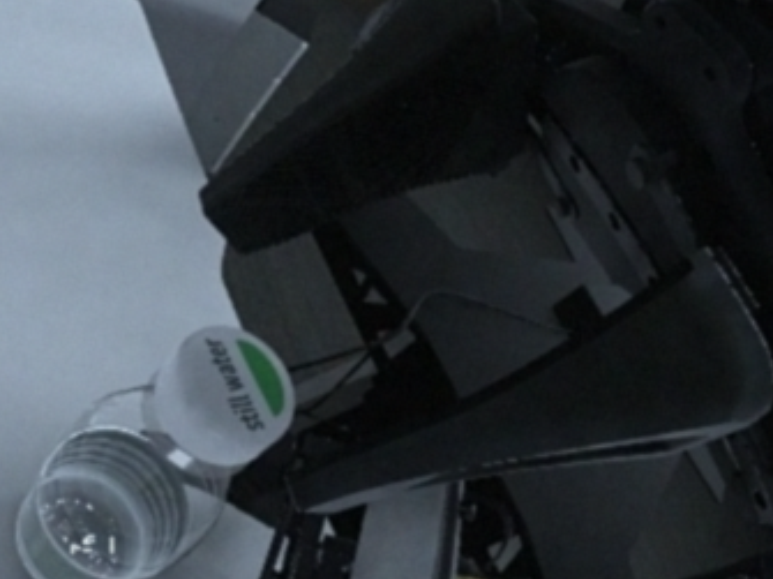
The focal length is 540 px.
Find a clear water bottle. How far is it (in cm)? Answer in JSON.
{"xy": [91, 540], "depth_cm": 13.3}
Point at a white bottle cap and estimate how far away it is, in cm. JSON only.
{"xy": [208, 407], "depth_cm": 10.8}
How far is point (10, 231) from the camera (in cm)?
29.2
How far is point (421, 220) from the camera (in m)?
0.60
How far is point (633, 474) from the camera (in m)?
0.59
